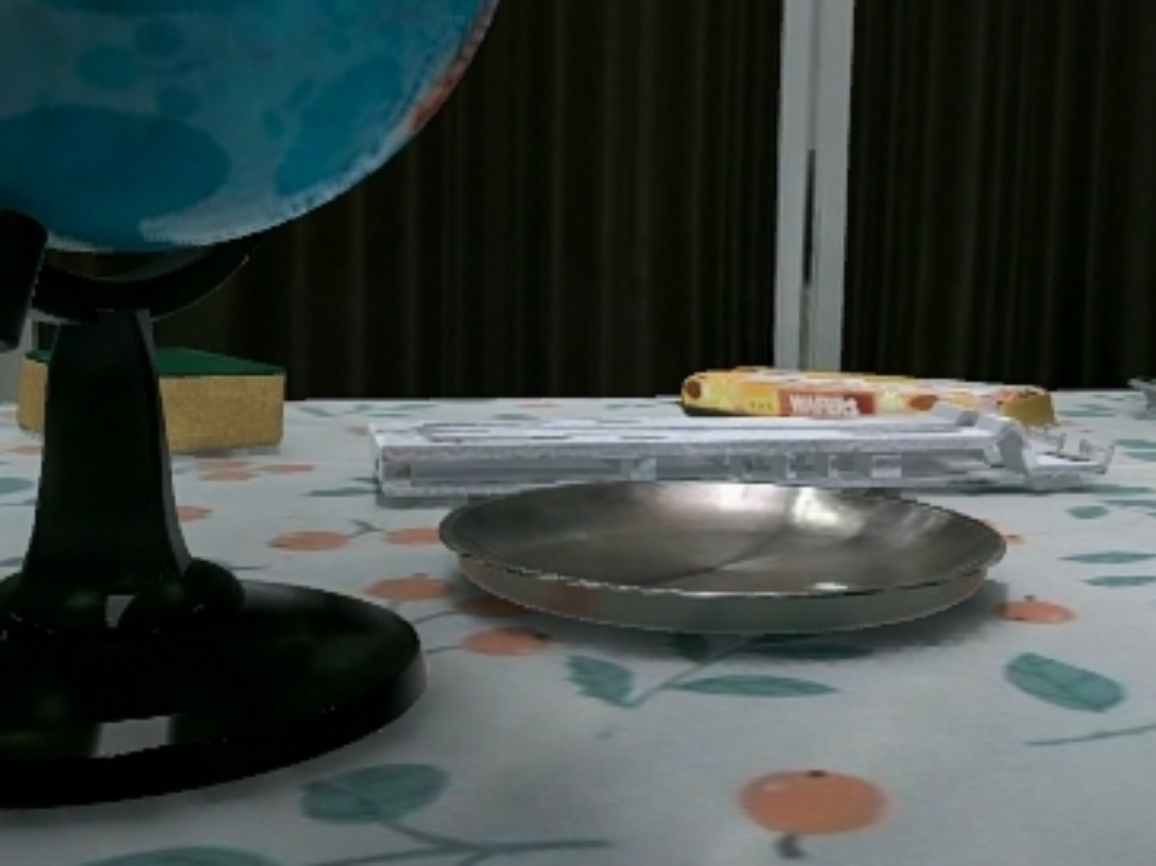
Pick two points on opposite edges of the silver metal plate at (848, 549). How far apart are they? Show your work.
True span ≈ 13.0 cm
Edges: (455, 557), (1002, 557)
Span in the image = 1002 - 455 = 547 px
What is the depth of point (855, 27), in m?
0.97
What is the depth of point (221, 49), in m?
0.19
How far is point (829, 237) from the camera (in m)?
0.97
